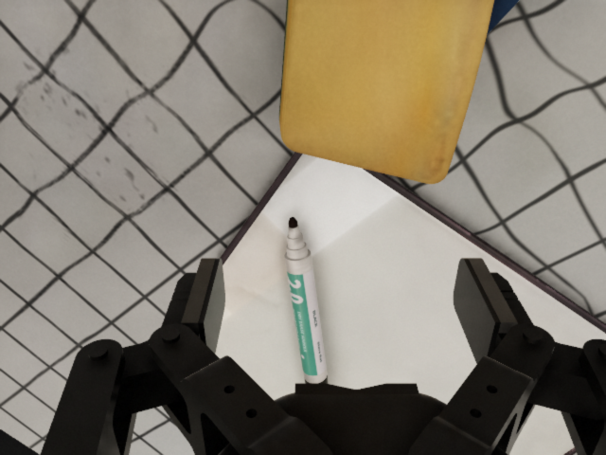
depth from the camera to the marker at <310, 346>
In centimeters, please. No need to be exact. 34 centimeters
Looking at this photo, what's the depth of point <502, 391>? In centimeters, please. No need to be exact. 12 centimeters
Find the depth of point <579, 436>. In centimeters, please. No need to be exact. 14 centimeters
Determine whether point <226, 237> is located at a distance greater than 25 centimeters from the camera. yep
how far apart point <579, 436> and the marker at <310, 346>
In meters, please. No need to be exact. 0.22 meters
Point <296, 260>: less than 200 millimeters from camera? nope
